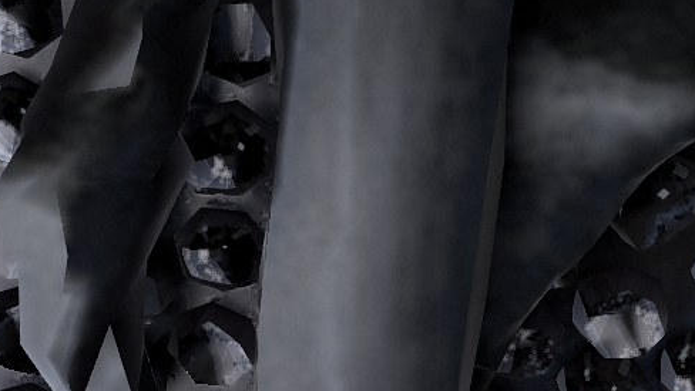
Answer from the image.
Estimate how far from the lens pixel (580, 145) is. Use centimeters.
I'd say 8.1 centimetres.

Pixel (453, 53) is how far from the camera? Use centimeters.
Approximately 6.6 centimetres.

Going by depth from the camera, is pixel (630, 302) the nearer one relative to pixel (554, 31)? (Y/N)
N

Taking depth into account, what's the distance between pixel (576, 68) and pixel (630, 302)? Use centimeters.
Estimated: 3.3 centimetres.

